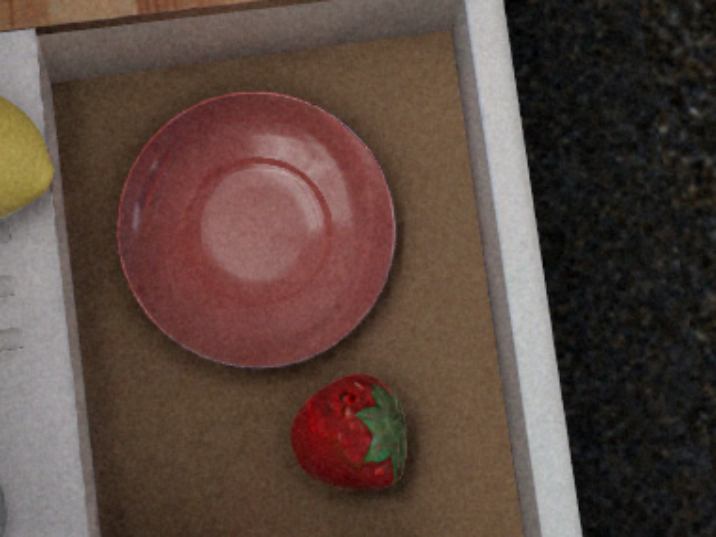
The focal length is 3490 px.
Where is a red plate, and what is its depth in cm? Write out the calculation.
Pixel: (260, 221)
Edges: (117, 229), (395, 229)
Apparent size = 395 - 117 = 278 px
True size ≈ 9.9 cm
Depth = focal length · true size / apparent size = 3490 · 9.9 / 278 = 124.3 cm
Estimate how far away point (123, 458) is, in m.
1.236
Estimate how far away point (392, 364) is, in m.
1.235
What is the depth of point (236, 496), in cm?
122.9
